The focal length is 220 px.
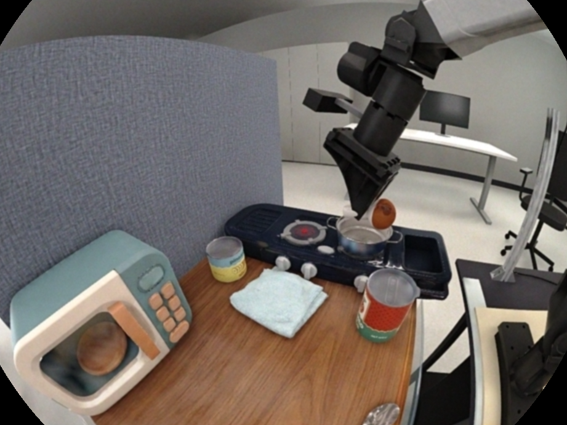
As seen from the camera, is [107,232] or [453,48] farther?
[107,232]

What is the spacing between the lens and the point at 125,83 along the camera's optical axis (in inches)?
8.44

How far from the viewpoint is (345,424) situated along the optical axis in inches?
6.08

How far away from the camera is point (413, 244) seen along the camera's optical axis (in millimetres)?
390

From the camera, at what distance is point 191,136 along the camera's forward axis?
0.354 meters

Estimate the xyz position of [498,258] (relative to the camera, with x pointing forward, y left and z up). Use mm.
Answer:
(1160, -1725, -388)

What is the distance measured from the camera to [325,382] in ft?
0.676

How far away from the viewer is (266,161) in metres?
0.612

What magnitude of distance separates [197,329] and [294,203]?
1.964 meters

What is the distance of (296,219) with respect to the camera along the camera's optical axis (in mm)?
474

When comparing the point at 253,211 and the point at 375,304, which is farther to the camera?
the point at 253,211

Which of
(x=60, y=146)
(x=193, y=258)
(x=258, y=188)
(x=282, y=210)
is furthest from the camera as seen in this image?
(x=258, y=188)

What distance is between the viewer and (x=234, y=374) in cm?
21.9

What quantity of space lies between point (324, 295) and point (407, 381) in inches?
7.18

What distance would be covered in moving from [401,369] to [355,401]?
0.242 feet

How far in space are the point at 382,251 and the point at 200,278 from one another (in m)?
0.327

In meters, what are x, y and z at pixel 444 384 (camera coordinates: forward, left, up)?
(0.368, -0.450, -0.483)
